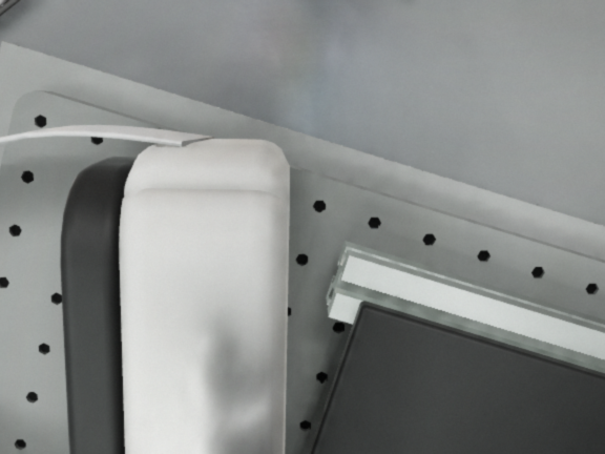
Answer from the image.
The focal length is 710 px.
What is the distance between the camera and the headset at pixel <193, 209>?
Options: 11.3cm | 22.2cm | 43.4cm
22.2cm
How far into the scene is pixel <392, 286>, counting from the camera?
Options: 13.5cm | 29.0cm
29.0cm
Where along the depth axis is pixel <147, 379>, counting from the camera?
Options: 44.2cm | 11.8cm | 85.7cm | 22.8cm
22.8cm
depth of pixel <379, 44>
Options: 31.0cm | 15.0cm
31.0cm
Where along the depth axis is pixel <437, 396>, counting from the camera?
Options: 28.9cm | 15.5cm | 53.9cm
28.9cm
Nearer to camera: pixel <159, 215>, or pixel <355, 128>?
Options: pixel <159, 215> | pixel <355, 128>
pixel <159, 215>
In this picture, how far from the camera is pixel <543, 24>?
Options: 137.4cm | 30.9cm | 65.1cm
30.9cm
